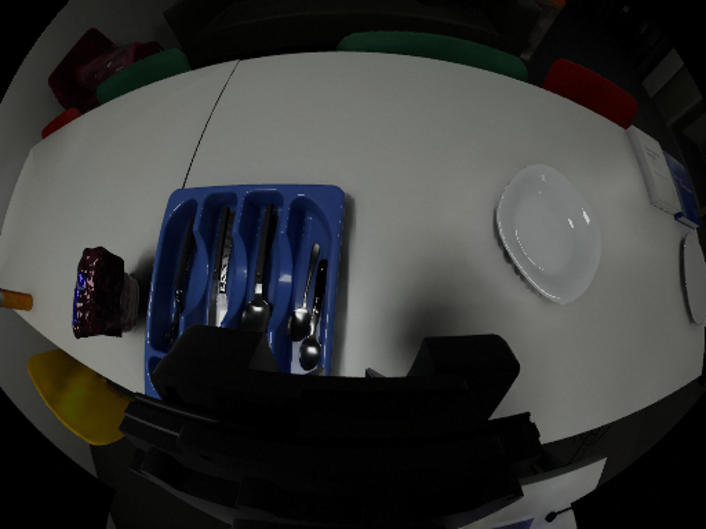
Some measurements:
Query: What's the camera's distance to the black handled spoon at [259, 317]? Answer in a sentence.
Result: Looking through the camera, the black handled spoon at [259, 317] is about 338 millimeters away.
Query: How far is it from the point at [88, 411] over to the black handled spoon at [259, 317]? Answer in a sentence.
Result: Taking depth into account, the point at [88, 411] and the black handled spoon at [259, 317] are 623 millimeters apart.
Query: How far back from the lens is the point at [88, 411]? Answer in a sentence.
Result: The point at [88, 411] lies at roughly 361 millimeters from the camera.
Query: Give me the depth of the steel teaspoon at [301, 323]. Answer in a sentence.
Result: Relative to the camera, the steel teaspoon at [301, 323] sits at a depth of 343 millimeters.
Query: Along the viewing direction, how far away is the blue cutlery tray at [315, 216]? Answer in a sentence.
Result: Measured from the camera, the blue cutlery tray at [315, 216] is 371 millimeters away.
